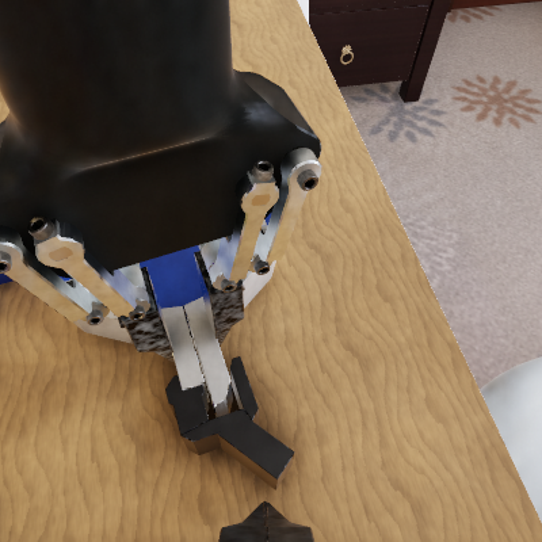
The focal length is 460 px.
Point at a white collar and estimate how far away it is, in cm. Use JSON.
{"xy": [218, 432], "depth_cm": 17.9}
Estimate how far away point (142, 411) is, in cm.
20.7
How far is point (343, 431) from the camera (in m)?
0.203
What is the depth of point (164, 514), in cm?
18.4
